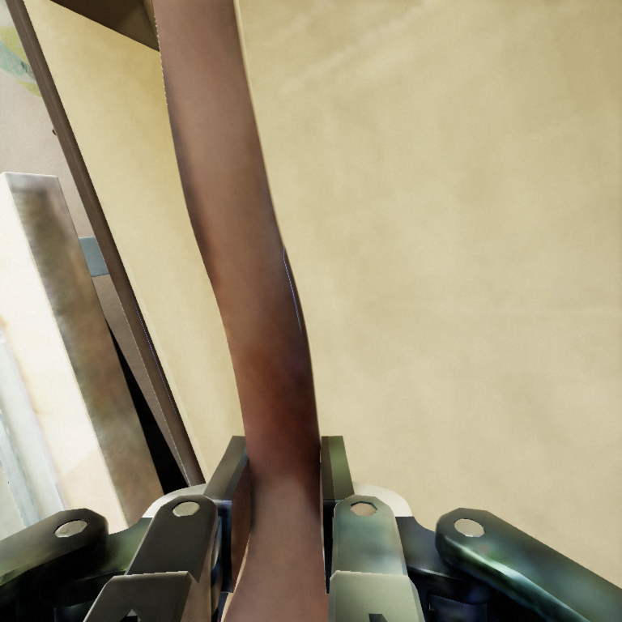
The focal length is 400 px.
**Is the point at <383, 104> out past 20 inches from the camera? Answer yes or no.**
No

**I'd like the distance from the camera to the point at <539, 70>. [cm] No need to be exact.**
16 centimeters

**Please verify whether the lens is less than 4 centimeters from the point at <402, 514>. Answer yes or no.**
No

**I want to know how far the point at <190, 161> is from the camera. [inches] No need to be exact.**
4 inches

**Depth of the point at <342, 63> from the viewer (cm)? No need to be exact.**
20 centimeters

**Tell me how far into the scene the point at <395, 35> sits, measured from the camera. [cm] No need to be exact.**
18 centimeters

